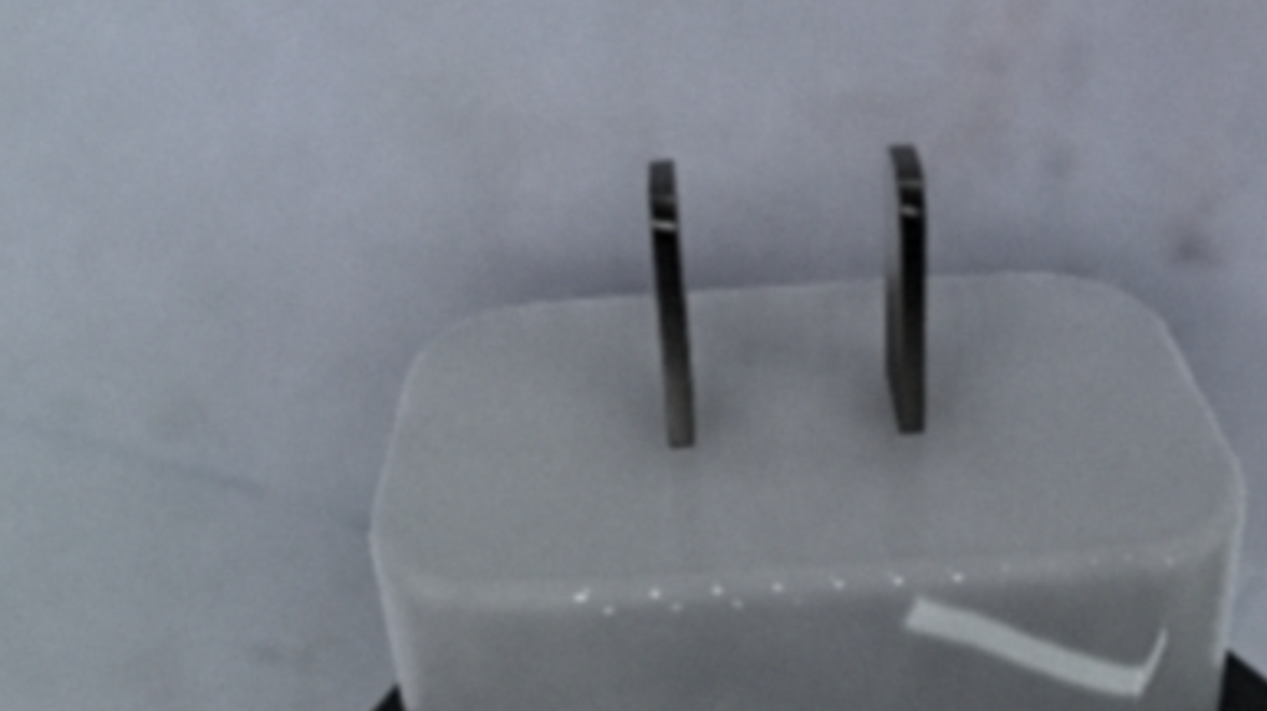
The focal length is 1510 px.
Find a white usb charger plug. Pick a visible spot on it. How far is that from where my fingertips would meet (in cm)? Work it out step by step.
Where the fingertips would meet: at (800, 697), depth ~ 10.9 cm
White usb charger plug: at (699, 501), depth ~ 8.1 cm
Ahead = object depth - fingertip depth = 8.1 - 10.9 = -2.8 cm
Right of the fingertips ~ -0.8 cm
Down from the fingertips ~ -2.1 cm
Straight-line distance = sqrt(ahead**2 + right**2 + down**2) = sqrt((-2.8)**2 + (-0.8)**2 + (-2.1)**2) = 3.6 cm
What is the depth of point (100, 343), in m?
0.126
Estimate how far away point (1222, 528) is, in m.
0.077
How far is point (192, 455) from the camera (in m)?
0.131
